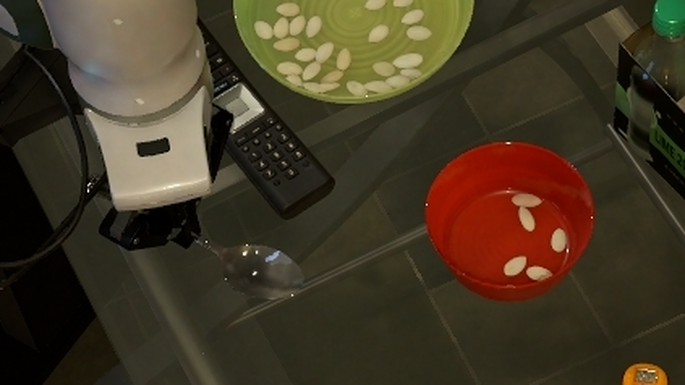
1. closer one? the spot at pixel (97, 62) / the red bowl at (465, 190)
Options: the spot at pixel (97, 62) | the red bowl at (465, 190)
the spot at pixel (97, 62)
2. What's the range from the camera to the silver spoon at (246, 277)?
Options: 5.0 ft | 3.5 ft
5.0 ft
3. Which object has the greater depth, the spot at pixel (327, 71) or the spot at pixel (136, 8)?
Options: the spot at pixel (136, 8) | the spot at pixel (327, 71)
the spot at pixel (327, 71)
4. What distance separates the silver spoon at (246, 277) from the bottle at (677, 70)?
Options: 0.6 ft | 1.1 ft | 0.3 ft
1.1 ft
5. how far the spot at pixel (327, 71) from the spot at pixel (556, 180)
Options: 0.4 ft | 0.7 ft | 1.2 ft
0.7 ft
